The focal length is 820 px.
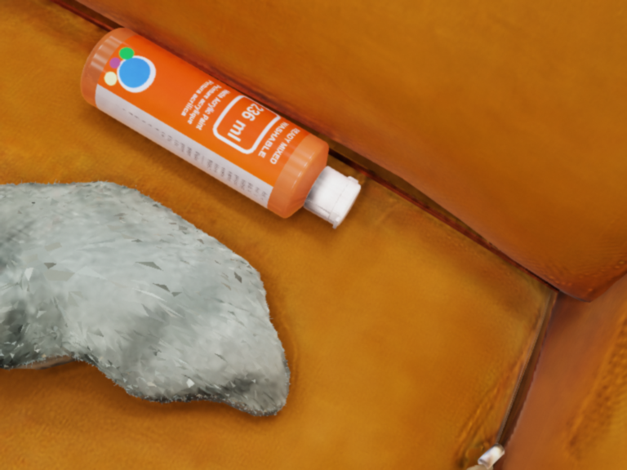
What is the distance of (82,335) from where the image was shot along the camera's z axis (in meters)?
0.378

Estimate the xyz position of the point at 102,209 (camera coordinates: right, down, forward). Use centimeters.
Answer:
(-10.6, -1.3, 41.3)

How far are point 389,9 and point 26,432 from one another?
0.266m

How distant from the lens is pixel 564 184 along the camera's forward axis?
1.264 feet

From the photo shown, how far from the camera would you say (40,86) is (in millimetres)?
487

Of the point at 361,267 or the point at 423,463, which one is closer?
the point at 423,463

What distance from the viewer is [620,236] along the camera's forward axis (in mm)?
403

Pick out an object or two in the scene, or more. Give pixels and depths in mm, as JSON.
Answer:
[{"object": "orange bottle", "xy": [272, 180], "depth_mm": 435}]

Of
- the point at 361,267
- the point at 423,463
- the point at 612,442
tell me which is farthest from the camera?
the point at 361,267

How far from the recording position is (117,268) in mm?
391

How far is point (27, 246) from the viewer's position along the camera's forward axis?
1.262 ft

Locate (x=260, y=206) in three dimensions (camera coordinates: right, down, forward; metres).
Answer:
(-0.031, -0.016, 0.473)

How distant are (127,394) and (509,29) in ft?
0.833

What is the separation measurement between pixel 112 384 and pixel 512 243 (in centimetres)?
22.2

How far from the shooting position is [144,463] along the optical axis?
405mm

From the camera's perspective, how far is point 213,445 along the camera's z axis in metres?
0.413

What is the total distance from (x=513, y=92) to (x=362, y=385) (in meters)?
0.174

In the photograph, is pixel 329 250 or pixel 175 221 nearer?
pixel 175 221
